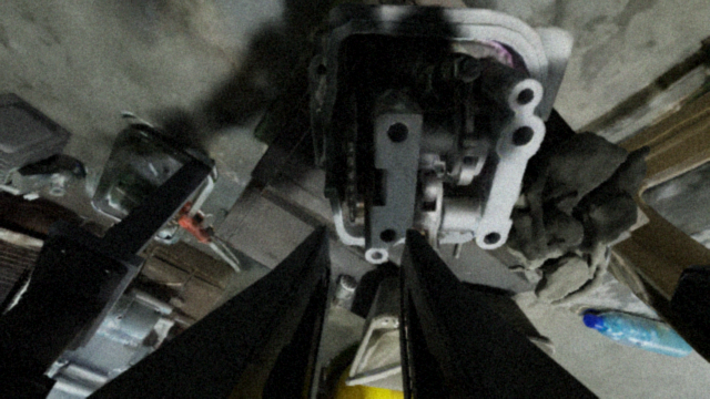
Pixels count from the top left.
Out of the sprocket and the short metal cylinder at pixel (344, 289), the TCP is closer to the sprocket.
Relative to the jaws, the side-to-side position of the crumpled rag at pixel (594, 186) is 165 mm to the right.
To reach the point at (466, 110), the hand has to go right.
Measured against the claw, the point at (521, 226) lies right.
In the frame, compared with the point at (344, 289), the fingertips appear higher.
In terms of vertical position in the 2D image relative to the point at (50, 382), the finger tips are further up.
